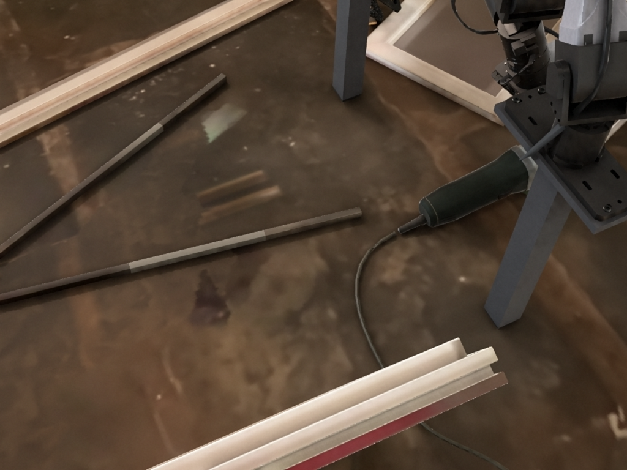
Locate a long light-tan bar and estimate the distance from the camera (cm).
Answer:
(152, 54), 164.4 cm

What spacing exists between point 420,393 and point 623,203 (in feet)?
1.332

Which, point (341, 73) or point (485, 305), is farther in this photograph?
point (341, 73)

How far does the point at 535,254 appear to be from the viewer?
115.6 cm

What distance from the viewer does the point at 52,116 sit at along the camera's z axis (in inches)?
61.01

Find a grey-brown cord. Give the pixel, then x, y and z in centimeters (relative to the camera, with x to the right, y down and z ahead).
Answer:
[384, 238], at (12.1, 0.6, 141.9)

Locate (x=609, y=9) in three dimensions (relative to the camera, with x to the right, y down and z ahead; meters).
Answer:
(0.308, -0.235, 0.870)

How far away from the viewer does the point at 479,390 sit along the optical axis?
706 mm

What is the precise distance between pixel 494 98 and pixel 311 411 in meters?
1.041

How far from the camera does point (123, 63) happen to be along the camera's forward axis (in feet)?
5.297

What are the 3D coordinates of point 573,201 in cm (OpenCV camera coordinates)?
(30.1, -3.9, 96.9)

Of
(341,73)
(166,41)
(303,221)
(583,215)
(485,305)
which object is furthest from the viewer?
(166,41)

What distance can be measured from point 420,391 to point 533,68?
1.970ft

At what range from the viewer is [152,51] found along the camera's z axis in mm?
1641

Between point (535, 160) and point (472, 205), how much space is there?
0.403 meters

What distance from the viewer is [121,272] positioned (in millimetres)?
1365

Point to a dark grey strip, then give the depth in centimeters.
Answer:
[13,295], 133.3 centimeters

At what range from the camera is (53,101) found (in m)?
1.563

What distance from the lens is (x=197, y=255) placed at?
54.86 inches

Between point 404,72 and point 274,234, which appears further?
point 404,72
